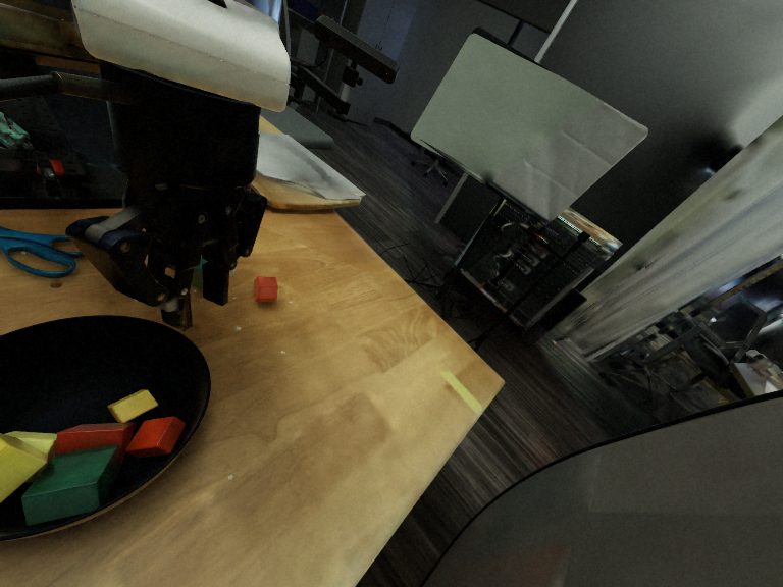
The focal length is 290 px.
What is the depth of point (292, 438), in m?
0.333
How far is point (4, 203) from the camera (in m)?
0.393
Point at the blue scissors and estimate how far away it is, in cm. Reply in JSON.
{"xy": [25, 241], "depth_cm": 35.3}
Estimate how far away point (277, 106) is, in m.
0.124
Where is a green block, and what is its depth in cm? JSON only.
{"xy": [77, 493], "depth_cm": 20.5}
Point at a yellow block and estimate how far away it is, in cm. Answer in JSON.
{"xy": [146, 401], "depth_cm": 28.0}
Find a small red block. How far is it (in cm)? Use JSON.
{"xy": [163, 433], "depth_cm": 25.5}
